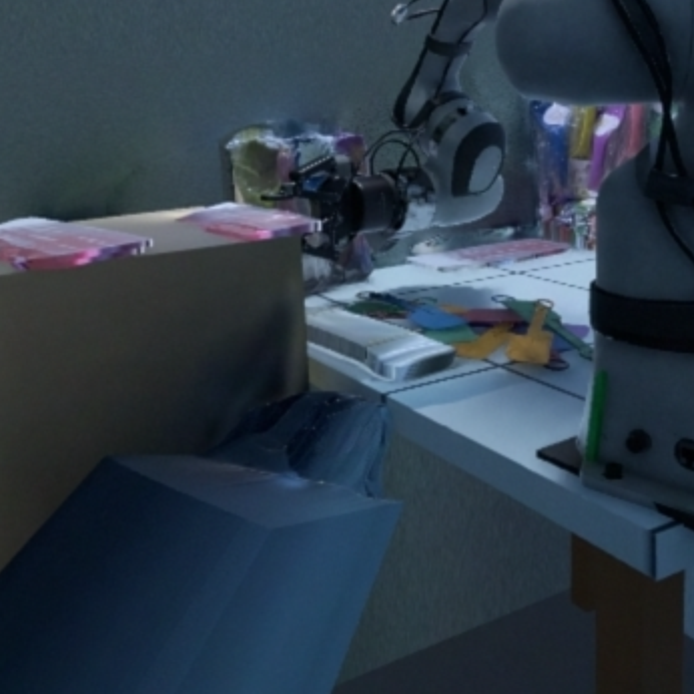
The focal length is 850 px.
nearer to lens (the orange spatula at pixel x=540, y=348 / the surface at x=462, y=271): The orange spatula at pixel x=540, y=348
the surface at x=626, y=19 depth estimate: 55.3 cm
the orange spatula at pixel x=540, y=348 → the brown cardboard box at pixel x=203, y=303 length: 37.2 cm
